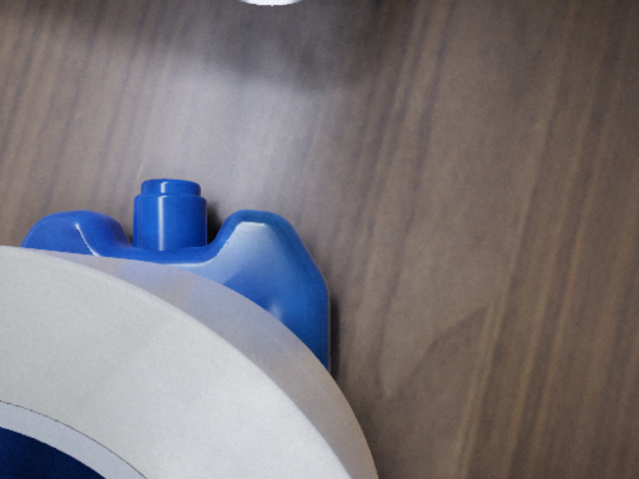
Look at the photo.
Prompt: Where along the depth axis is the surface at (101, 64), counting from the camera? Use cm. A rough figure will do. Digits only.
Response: 16

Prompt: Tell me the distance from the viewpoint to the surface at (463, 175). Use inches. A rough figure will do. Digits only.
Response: 6

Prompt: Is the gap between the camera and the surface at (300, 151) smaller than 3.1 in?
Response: No

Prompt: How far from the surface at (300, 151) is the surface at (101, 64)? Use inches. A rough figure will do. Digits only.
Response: 3

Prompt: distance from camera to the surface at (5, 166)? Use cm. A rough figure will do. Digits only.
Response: 16

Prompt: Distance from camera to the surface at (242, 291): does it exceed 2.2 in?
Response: Yes

